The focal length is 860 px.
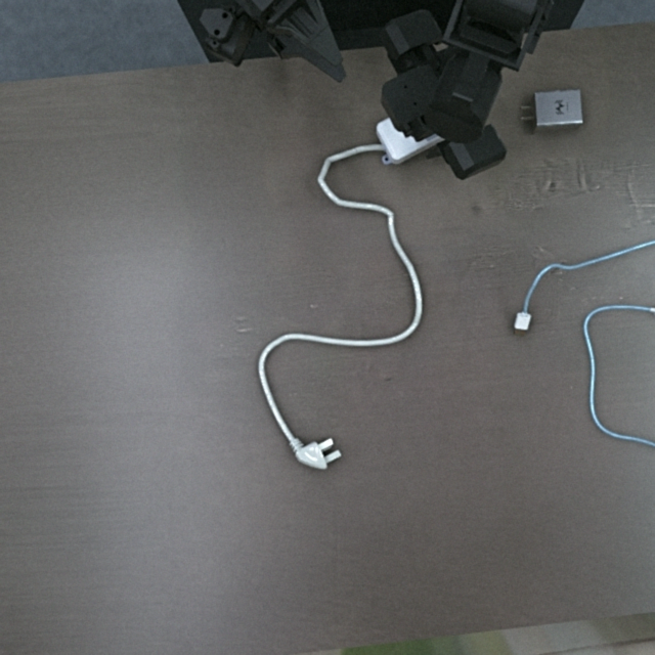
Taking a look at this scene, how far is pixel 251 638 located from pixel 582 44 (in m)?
0.80

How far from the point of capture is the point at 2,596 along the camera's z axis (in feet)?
3.37

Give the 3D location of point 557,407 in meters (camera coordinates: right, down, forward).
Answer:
(0.267, 0.093, 1.004)

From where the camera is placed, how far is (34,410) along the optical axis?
3.412 feet

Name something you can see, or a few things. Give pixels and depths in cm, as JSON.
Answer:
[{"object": "silver charger adapter", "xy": [568, 115], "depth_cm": 99.9}, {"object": "power strip cord", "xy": [412, 274], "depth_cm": 100.7}, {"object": "light blue usb charging cable", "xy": [521, 323], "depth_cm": 99.4}]

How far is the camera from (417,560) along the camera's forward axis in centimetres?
100.1

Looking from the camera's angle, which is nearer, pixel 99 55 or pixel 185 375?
pixel 185 375

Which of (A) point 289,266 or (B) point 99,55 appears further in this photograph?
(B) point 99,55

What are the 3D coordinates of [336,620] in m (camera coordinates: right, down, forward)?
(0.010, 0.340, 1.002)

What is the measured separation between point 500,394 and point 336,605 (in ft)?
1.02

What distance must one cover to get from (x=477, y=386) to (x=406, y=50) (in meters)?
0.39

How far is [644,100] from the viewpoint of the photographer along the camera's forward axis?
1.02m

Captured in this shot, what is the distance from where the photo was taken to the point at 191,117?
105.4cm

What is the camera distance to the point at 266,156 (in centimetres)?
104.5

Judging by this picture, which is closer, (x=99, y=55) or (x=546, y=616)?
(x=546, y=616)

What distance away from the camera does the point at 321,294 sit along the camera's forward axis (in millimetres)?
1029

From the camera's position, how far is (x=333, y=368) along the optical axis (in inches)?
40.25

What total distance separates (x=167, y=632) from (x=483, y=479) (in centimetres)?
41.1
